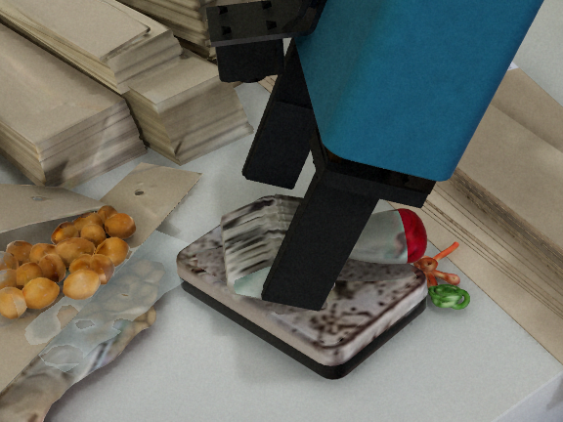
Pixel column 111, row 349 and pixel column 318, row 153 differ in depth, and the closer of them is pixel column 318, row 153.
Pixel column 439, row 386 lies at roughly 0.437 meters from the camera.
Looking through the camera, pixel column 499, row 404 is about 0.427 meters away.
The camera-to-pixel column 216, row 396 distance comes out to 0.443 meters.
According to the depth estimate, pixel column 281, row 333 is 0.449 meters from the camera.
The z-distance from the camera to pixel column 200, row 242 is 0.494 meters.
